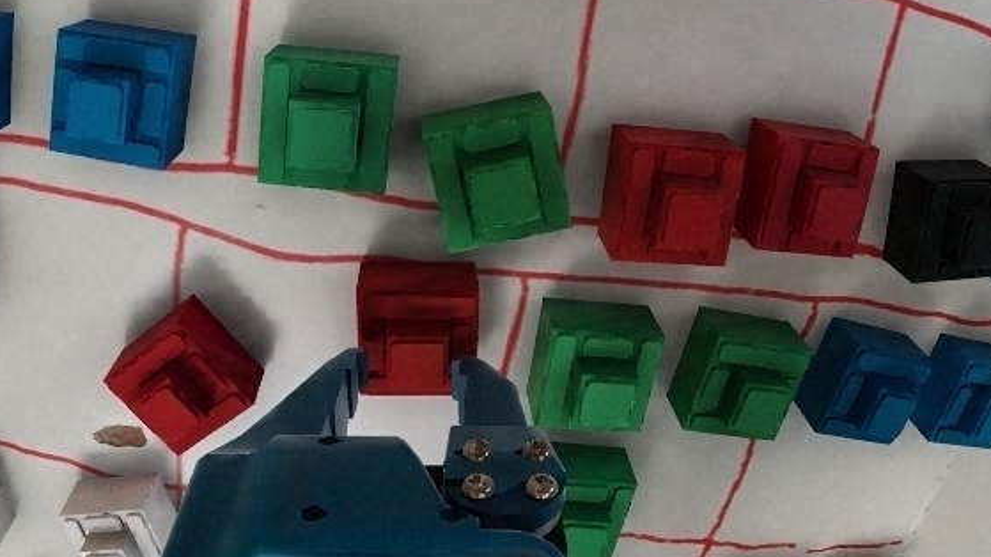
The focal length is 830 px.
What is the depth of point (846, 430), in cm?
23.2
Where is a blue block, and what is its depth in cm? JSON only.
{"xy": [857, 384], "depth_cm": 22.6}
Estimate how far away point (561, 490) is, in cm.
12.7
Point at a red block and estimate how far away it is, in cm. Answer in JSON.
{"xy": [835, 171], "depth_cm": 20.3}
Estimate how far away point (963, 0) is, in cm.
20.4
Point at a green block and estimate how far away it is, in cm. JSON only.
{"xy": [312, 123], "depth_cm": 18.5}
